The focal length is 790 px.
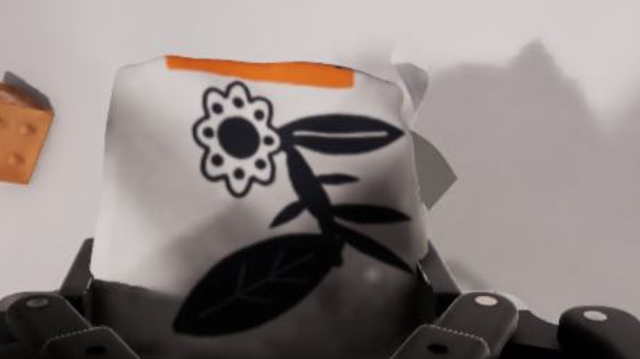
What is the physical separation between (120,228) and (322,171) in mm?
47

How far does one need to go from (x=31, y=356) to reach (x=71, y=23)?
1.400ft

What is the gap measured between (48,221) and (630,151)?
355mm

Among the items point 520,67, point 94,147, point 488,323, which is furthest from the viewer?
point 94,147

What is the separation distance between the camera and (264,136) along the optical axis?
0.608 feet

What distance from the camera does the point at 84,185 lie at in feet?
1.62

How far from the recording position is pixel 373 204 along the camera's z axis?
0.18 m

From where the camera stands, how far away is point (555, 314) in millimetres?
334

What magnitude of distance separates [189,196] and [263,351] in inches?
1.50

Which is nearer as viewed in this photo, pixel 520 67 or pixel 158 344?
pixel 158 344

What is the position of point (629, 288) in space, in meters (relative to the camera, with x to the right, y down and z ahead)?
(0.120, 0.043, 0.321)

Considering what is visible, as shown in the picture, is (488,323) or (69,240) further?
(69,240)

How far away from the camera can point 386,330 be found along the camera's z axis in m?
0.17

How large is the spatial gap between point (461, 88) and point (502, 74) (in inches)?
0.74

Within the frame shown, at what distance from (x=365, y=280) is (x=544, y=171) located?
194 millimetres

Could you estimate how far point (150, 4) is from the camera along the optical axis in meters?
0.48

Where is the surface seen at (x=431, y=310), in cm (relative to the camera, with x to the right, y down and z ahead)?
(2.2, 2.7, 16.2)

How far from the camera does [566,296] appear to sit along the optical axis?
13.08 inches

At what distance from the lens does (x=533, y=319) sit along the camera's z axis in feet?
0.52

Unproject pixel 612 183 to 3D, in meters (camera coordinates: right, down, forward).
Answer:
(0.116, 0.002, 0.329)

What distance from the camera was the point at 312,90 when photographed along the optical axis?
19.3cm

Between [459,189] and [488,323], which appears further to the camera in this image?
[459,189]

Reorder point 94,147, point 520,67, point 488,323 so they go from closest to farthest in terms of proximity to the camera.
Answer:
1. point 488,323
2. point 520,67
3. point 94,147
